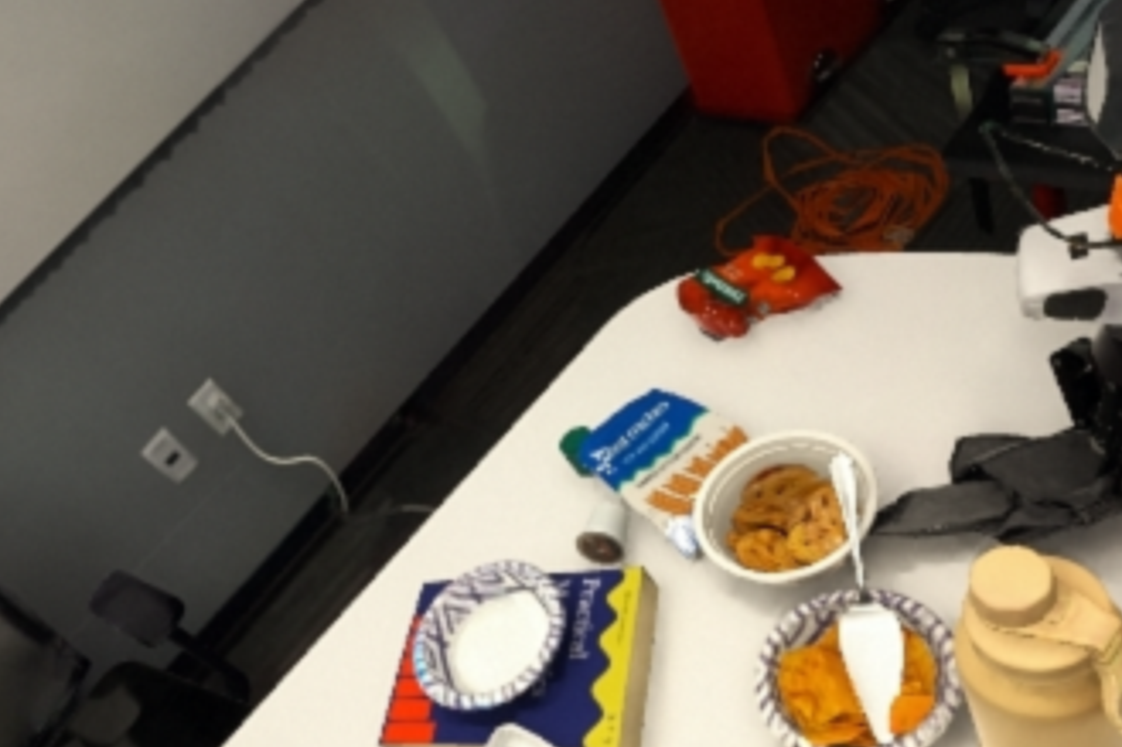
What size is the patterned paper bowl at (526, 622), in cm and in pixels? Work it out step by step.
Actual size ≈ 15.1 cm
Edge pixels: (429, 695), (548, 577)
Size in pixels = √((548 − 429)² + (695 − 577)²) = 168 px
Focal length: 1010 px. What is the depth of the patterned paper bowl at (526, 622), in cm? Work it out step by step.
Distance = focal length × actual size / size in pixels = 1010 × 15.1 / 168 = 90.8 cm
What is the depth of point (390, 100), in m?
2.118
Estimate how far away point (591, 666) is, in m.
0.885
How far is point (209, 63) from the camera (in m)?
1.850
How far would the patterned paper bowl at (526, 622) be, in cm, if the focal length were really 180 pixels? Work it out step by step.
Distance = focal length × actual size / size in pixels = 180 × 15.1 / 168 = 16.2 cm
